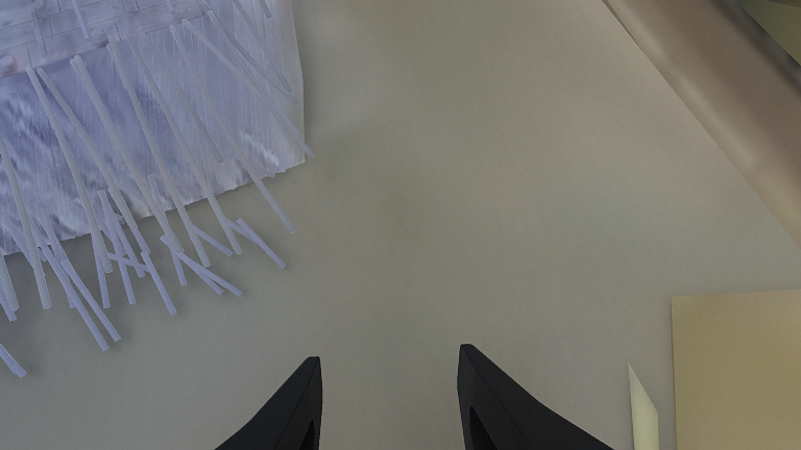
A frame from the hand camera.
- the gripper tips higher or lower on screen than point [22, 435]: higher
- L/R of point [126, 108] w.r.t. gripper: left
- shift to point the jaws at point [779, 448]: 161 mm to the right, 78 mm down
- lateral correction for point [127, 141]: left
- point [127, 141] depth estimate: 216 mm
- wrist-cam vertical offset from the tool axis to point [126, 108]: 44 mm up
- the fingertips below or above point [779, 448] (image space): above
